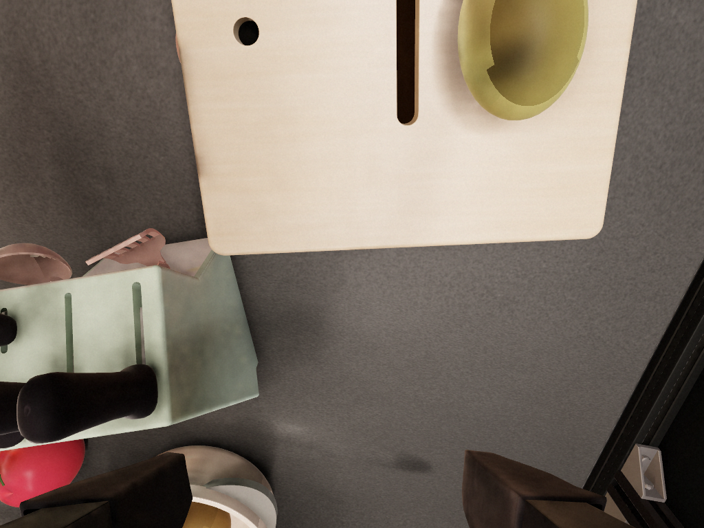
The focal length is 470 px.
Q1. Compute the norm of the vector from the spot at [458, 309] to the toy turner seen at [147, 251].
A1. 19 centimeters

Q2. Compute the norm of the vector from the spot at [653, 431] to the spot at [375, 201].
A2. 29 centimeters

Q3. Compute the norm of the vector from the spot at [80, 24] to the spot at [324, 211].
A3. 18 centimeters

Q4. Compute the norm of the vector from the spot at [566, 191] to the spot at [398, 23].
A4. 13 centimeters

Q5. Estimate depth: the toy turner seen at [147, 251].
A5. 22 centimeters

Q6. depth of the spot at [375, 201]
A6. 17 centimeters

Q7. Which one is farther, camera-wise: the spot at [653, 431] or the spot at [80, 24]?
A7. The spot at [653, 431]

